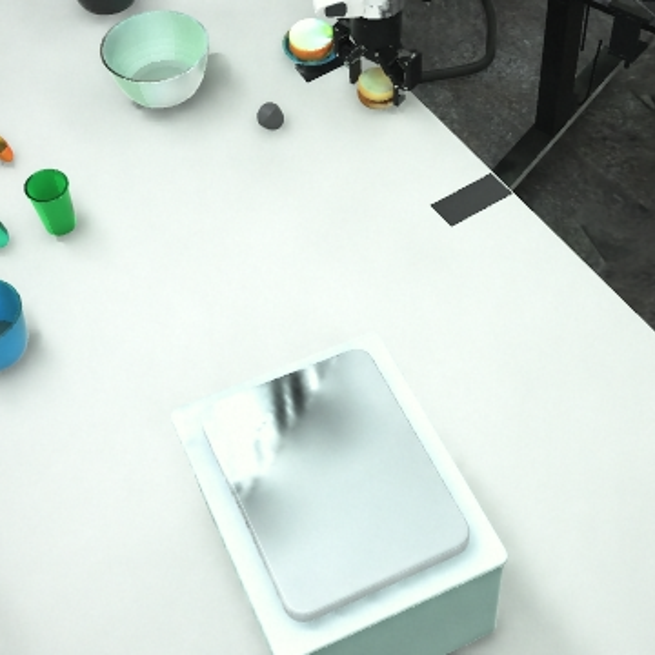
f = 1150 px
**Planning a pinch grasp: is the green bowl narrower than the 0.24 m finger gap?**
Yes

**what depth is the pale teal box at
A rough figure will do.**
I'd estimate 1.1 m.

